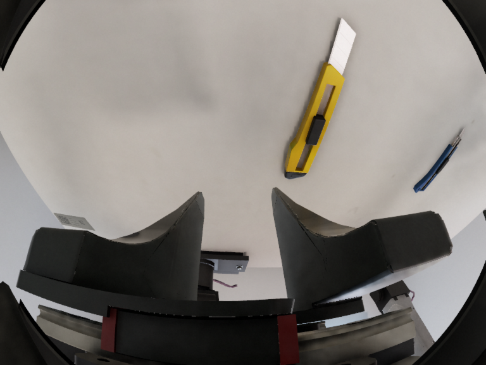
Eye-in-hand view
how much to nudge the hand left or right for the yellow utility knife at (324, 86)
Right: 84 millimeters.
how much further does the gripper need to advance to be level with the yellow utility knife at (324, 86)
Around 97 millimeters.
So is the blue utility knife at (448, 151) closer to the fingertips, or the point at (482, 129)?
The blue utility knife at (448, 151).
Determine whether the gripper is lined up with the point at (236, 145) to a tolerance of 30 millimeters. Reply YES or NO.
NO.
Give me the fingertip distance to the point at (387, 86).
Around 197 millimeters.
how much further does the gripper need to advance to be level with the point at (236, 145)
Around 100 millimeters.
